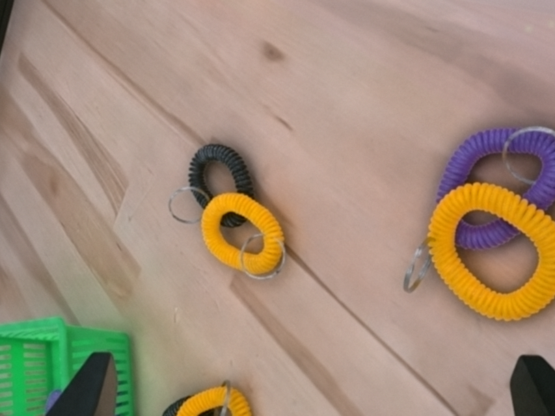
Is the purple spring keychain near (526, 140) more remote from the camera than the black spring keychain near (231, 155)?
No

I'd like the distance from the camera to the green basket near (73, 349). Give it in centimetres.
It's roughly 41.1 centimetres from the lens.

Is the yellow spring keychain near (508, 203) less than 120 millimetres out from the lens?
No

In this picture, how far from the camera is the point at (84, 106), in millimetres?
The depth is 515 millimetres.

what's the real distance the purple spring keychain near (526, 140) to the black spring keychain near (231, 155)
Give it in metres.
approx 0.170 metres

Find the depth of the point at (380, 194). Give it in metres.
Its depth is about 0.305 metres.

